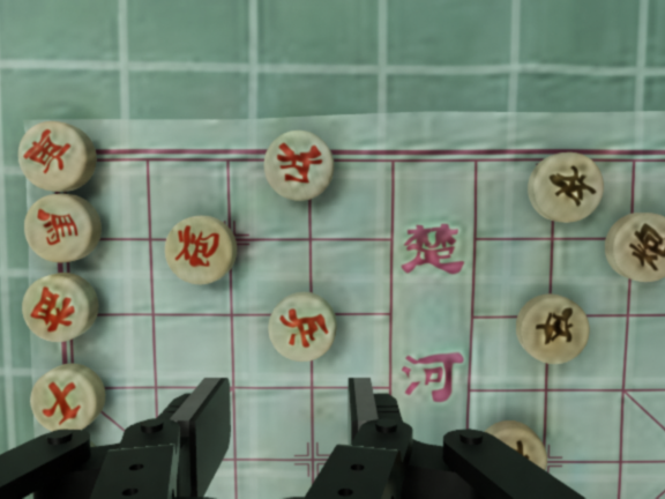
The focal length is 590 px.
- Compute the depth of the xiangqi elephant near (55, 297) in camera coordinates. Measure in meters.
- 0.217 meters
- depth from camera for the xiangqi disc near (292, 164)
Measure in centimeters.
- 21.0 centimeters
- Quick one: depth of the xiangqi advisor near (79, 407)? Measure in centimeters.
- 22.1 centimeters
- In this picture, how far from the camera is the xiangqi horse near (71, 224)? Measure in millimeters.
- 214 millimeters
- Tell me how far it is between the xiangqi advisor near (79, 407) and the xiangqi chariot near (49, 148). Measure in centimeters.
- 9.5 centimeters
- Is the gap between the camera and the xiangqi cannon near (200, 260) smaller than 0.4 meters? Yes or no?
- Yes
